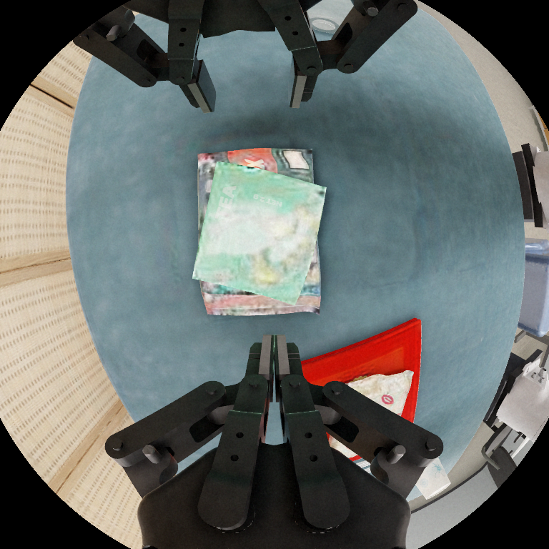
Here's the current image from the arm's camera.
How far back from the lens is point 332,135?
=> 6.5 inches.
From where the camera stands, is the green sachet at pixel 250,204 or point 73,306 closer?
=> The green sachet at pixel 250,204.
Between point 270,215 and point 173,76, which is at greater depth?
=> Point 270,215.
More than 10 inches between the camera and point 125,194? Yes or no?
=> No.
Work out how far point 206,161 is from the camera's viewpoint.
=> 6.4 inches.
Please tell me the depth of point 168,280 as seen from the camera.
=> 7.3 inches.
